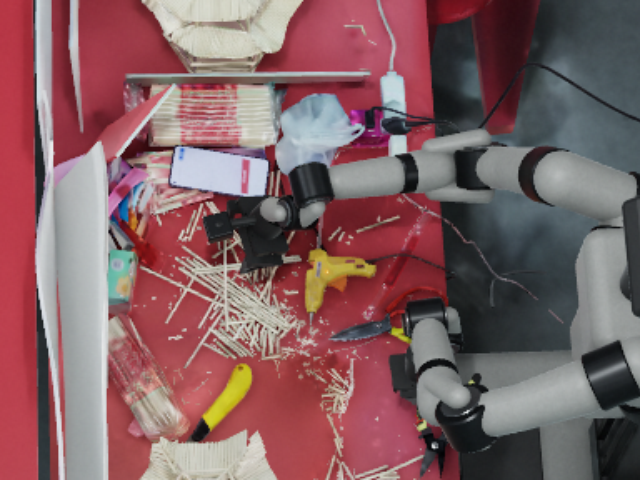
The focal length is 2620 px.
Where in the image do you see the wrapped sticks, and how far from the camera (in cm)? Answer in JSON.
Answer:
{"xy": [147, 404], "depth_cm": 424.8}

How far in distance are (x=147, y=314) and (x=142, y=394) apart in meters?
0.15

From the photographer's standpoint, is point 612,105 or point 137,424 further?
point 612,105

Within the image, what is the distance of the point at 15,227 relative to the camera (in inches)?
172.60

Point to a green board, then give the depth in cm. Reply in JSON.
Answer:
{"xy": [229, 77], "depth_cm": 436.1}

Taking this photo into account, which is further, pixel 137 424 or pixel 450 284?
pixel 450 284

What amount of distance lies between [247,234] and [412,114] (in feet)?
1.45

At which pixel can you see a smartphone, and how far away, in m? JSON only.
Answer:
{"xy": [215, 174], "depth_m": 4.410}

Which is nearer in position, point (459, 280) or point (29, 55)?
point (29, 55)

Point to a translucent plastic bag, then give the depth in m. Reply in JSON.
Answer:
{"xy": [304, 135], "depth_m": 4.402}

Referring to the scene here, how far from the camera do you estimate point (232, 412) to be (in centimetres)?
428.6

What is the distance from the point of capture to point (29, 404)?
427.5 cm

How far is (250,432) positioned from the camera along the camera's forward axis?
4275 mm

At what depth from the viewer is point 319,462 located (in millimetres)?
4263

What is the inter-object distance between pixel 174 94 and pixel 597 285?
0.90 m

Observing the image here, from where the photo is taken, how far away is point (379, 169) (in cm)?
412.7

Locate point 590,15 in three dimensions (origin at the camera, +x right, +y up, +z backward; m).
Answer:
(0.555, 0.459, -5.374)

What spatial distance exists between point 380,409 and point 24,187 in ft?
2.33

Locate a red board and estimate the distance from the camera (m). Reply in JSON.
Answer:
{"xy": [115, 147], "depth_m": 4.090}

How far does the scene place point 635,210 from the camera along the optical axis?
148.72 inches

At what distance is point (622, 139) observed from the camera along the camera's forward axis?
17.317 feet

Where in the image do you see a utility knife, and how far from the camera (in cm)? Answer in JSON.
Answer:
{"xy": [222, 407], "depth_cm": 426.7}

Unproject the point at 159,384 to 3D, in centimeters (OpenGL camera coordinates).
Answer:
(-26.2, -23.5, -427.0)
